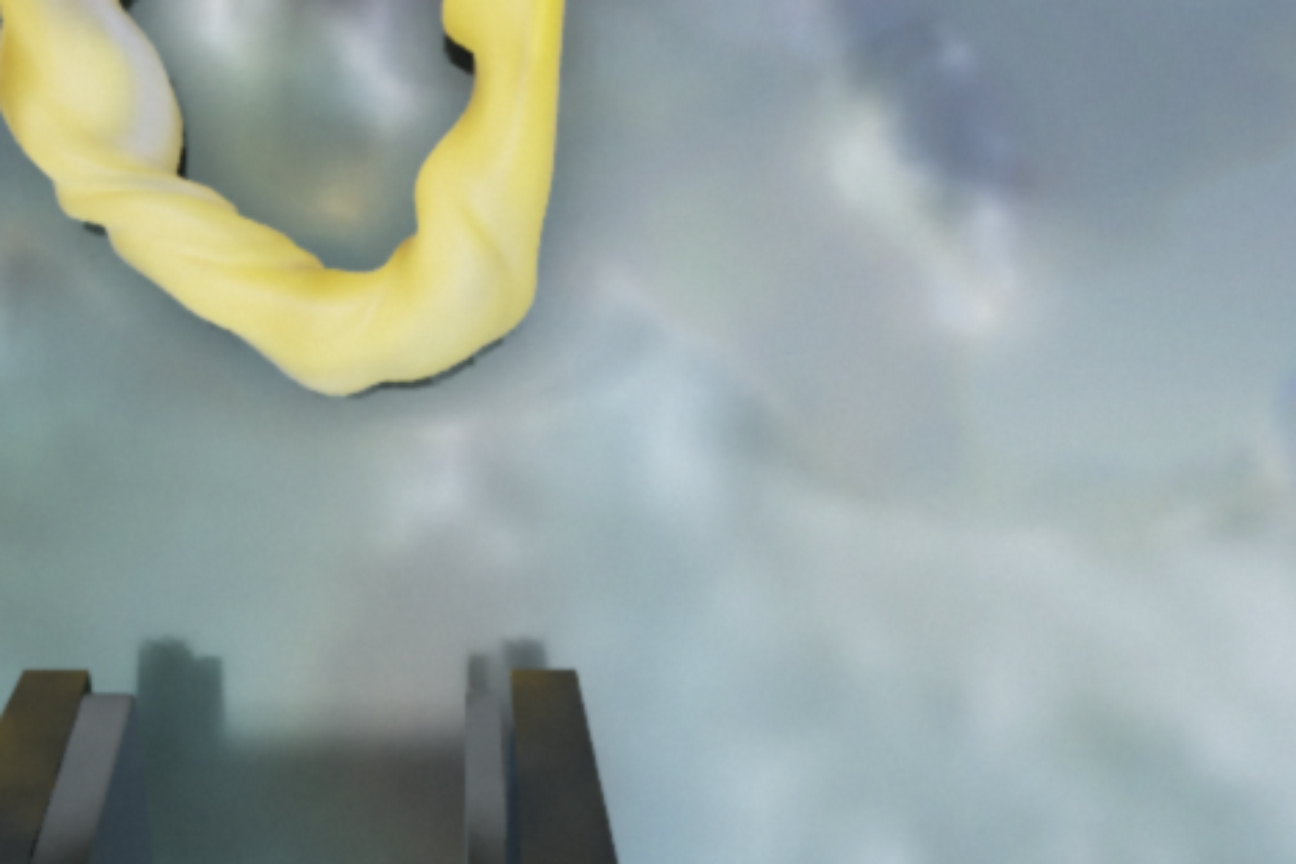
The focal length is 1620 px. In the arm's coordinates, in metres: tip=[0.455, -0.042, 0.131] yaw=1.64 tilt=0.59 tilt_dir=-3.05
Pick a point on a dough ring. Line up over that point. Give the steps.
Dough ring: at (123, 103)
Going straight down, the gripper lands at: (349, 721)
Error right in the image: about -0.018 m
Error up in the image: about 0.053 m
Image right, in the arm's axes = (cos(yaw), sin(yaw)) = (cos(1.64), sin(1.64)) = (-0.069, 0.998)
Image up, in the arm's axes = (-sin(yaw), cos(yaw)) = (-0.998, -0.069)
Move = error right * image right + error up * image up = -0.018 * (-0.069, 0.998) + 0.053 * (-0.998, -0.069) = (-0.052, -0.022) m
New position = tip + move = (0.455, -0.042) + (-0.052, -0.022) = (0.403, -0.064) m
Distance to move = sqrt((-0.052)^2 + (-0.022)^2) = 0.056 m
Lined up before moving (within 0.02 m)? 0.056 >= 0.02, so no
